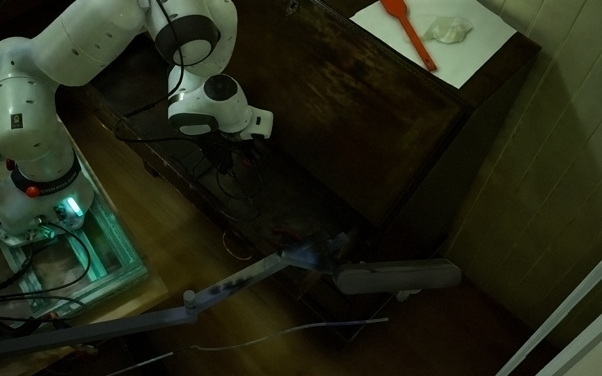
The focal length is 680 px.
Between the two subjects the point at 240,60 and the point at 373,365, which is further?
the point at 373,365

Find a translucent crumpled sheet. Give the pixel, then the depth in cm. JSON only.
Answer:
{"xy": [454, 29], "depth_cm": 156.7}

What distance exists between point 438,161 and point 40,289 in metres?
0.89

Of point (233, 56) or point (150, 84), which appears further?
point (150, 84)

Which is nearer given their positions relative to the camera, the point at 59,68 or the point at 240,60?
the point at 59,68

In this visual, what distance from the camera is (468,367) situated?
7.375ft

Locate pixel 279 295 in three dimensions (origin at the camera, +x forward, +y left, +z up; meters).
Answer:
(2.335, 0.074, -0.371)

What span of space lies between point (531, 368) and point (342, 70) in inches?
37.87

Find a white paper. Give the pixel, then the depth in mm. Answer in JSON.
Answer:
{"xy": [460, 64], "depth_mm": 1521}

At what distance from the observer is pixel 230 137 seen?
62.28 inches

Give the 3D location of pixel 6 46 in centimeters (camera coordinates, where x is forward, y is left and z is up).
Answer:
(122.0, 53.0, 25.4)

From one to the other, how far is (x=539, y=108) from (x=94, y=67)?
3.665 feet

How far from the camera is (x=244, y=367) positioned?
7.194 feet

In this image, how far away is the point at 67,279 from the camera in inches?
57.62

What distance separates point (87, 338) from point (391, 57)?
91.4cm

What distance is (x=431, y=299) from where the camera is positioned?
2.37 meters

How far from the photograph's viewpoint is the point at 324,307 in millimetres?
2122

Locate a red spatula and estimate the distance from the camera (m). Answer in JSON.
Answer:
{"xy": [400, 12], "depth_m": 1.582}

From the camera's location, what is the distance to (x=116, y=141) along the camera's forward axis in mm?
2630

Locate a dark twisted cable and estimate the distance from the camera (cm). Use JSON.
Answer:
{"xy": [22, 271], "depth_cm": 141.0}

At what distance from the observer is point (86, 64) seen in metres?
1.13
